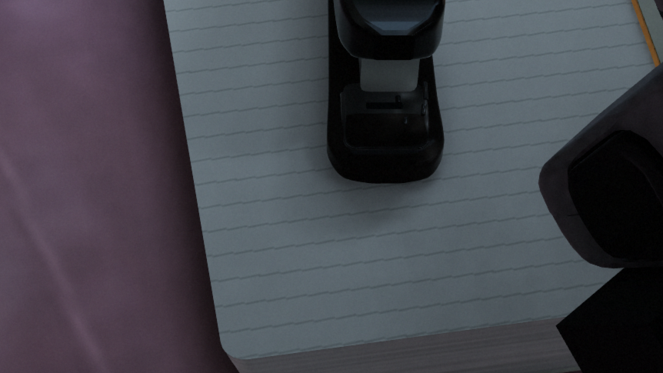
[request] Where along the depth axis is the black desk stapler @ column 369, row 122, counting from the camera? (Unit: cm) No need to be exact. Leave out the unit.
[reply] 50
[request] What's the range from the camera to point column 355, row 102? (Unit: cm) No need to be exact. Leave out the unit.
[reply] 50
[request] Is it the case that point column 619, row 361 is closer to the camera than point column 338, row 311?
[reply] Yes
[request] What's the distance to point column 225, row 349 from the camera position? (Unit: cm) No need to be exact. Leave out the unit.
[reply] 46
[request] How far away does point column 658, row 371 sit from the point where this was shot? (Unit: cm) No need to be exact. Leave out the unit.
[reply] 30
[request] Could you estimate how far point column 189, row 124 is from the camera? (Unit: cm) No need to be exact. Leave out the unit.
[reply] 51
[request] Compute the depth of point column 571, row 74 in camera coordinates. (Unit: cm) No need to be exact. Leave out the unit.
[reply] 52
